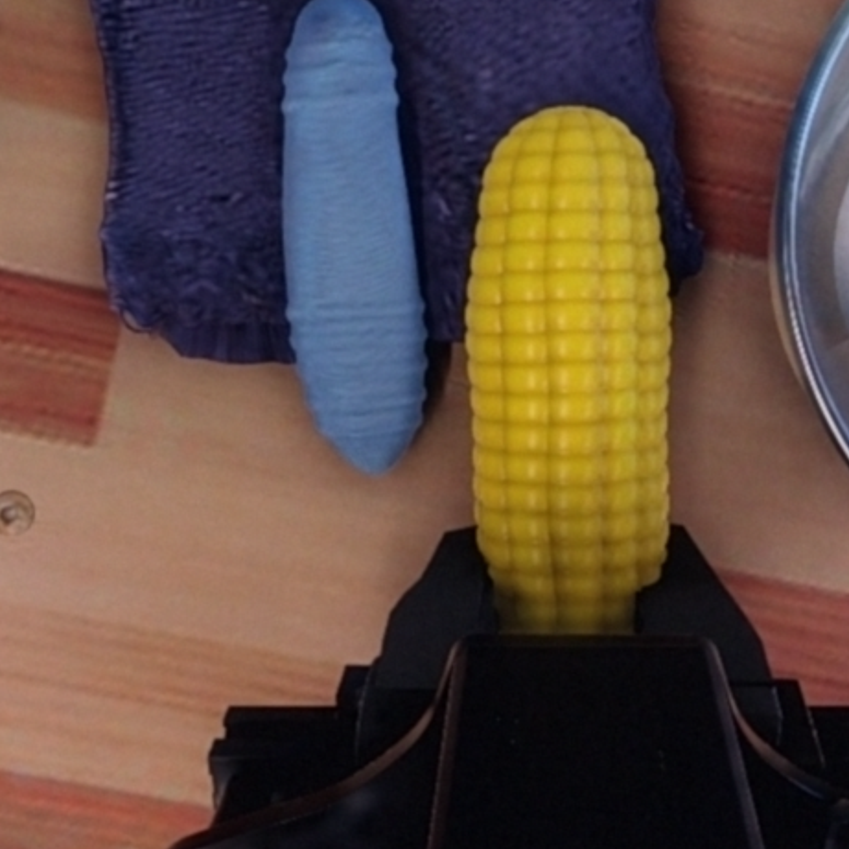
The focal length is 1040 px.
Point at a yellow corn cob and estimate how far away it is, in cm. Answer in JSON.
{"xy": [562, 470], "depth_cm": 15.4}
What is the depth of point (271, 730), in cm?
14.4
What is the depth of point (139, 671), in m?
0.188
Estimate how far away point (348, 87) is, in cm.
17.1
